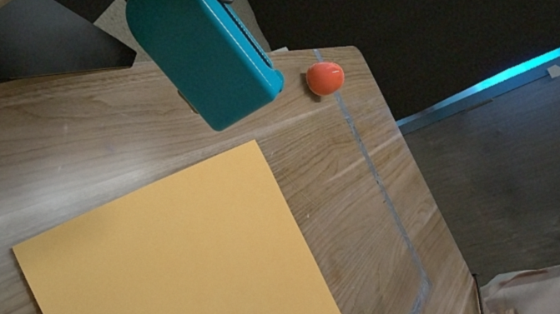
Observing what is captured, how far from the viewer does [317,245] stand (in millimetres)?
561

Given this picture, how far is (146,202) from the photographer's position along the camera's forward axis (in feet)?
1.257

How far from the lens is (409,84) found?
6.679 feet

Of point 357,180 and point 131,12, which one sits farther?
point 357,180

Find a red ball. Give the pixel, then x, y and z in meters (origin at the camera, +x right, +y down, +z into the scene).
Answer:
(318,77), at (0.061, -0.128, 0.666)

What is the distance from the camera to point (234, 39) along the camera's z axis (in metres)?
0.214

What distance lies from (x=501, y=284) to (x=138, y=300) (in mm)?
1077

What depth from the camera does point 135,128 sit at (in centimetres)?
40.5

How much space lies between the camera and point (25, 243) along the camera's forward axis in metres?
0.295

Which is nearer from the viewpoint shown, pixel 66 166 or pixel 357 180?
pixel 66 166

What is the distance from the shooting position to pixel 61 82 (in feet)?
1.184

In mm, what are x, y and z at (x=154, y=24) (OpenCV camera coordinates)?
(-67, -71, 221)

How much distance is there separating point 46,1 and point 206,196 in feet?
0.868

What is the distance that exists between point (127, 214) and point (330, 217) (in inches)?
12.57

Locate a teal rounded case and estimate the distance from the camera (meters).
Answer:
[239, 77], 0.223 meters

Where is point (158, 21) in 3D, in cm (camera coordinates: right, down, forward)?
(-6.5, -7.2, 21.9)

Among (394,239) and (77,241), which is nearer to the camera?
(77,241)

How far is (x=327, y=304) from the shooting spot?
52.9 cm

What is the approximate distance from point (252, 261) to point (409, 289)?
0.358 metres
